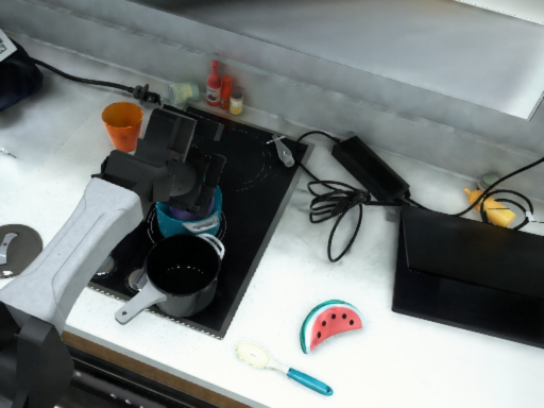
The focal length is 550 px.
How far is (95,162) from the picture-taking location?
1087 mm

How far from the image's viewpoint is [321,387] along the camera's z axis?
2.694ft

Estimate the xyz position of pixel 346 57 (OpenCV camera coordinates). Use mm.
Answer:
(55, -108, 407)

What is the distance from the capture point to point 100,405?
108.0 centimetres

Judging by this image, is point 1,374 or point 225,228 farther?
point 225,228

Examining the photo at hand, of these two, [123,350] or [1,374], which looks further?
[123,350]

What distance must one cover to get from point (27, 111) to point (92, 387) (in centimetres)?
58.4

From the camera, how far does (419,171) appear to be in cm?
116.2

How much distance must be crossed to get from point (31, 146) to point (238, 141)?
414 mm

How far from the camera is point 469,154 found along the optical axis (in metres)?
1.123

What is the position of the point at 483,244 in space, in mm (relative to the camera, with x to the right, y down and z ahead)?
(376, 73, 976)

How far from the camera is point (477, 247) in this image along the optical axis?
964 mm

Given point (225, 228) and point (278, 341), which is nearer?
point (278, 341)

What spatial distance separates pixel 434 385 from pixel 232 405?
12.90 inches

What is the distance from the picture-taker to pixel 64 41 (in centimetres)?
129.8

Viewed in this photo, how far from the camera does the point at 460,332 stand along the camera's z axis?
92.1 centimetres

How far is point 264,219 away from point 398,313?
0.295 metres
